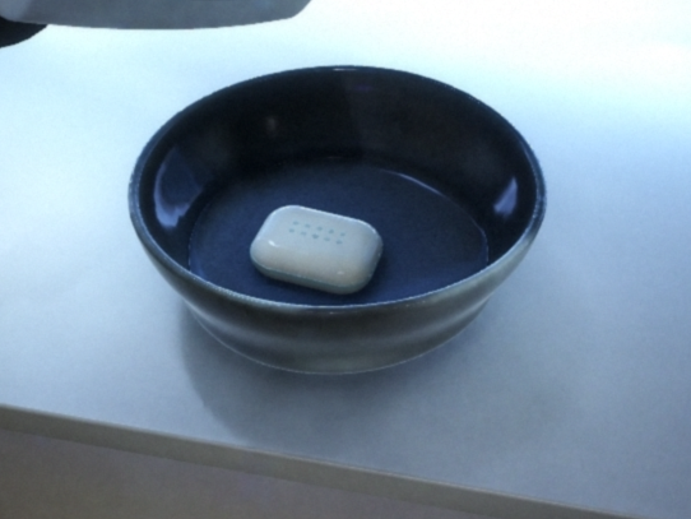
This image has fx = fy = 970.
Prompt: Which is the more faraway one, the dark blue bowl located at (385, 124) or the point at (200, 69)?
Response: point at (200, 69)

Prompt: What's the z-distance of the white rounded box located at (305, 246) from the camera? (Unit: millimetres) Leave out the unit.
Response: 459

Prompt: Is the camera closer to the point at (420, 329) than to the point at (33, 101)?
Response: yes

